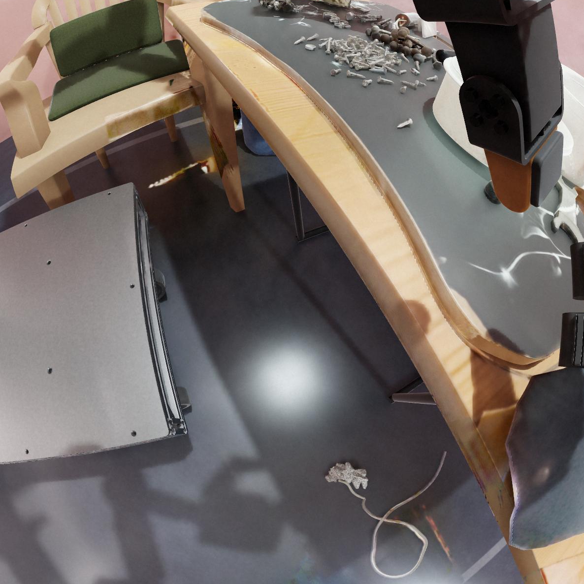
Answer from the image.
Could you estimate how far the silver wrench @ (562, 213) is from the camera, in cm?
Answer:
~19.8 cm.
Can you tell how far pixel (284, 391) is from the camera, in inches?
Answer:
~33.4 in.
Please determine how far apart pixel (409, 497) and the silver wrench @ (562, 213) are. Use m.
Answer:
~0.874 m.
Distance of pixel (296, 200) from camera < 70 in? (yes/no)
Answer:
Yes.
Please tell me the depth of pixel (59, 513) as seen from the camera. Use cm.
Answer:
~59.6 cm.
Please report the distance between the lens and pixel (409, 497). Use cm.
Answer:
~73.8 cm.
